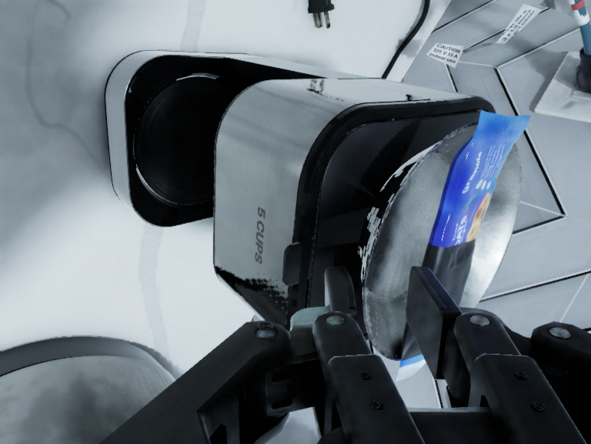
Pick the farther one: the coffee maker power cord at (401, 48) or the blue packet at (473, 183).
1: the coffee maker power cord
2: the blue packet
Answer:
1
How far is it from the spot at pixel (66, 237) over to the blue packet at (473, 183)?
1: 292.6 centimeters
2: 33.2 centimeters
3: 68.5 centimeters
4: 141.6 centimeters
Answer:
2
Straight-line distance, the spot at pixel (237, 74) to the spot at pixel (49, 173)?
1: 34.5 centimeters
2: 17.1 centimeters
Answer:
2
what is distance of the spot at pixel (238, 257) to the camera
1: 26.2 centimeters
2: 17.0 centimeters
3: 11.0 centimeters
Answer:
1
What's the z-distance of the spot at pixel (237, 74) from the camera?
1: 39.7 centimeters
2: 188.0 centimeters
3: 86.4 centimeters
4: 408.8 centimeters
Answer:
1
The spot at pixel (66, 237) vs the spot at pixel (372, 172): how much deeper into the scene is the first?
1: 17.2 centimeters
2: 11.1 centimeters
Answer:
1
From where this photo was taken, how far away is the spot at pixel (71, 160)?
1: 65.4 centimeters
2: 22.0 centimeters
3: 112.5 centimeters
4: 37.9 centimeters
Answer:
4
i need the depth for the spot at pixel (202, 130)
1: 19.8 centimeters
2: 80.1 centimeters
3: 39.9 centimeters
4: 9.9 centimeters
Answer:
3
